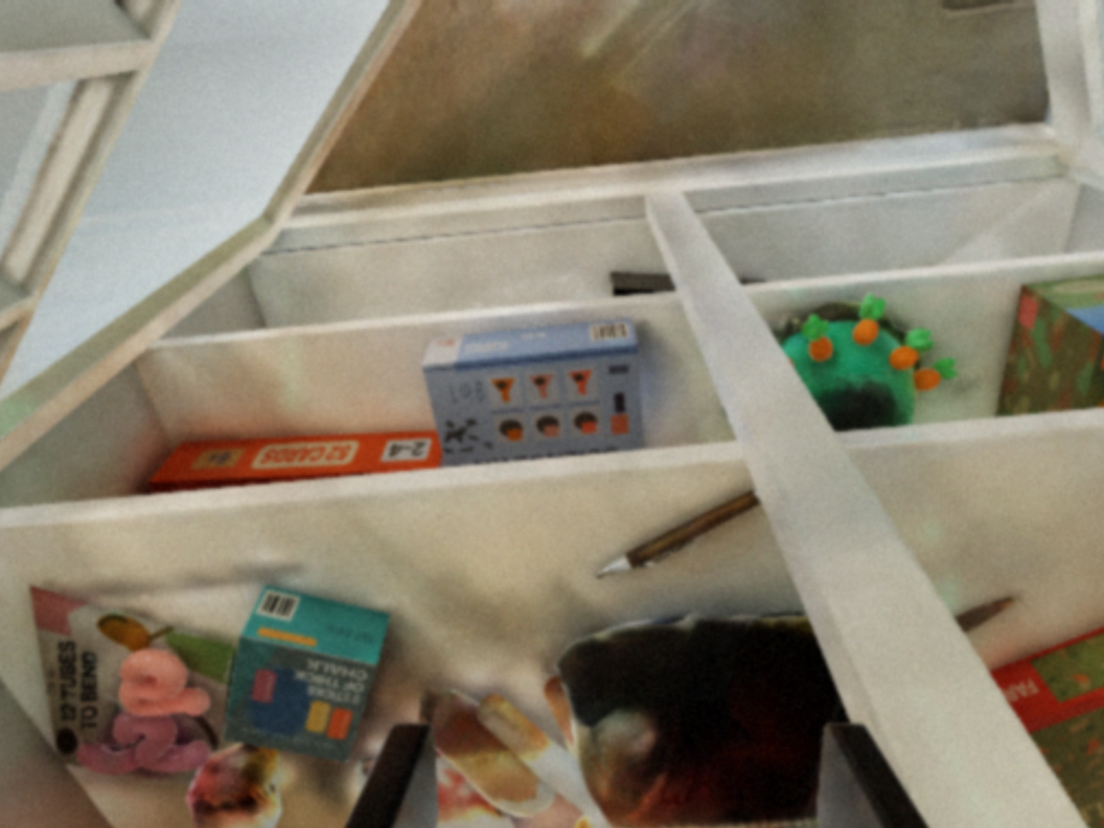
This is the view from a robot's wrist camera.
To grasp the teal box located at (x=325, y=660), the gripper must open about 0.082 m.
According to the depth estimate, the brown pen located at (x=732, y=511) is 0.451 m from the camera.
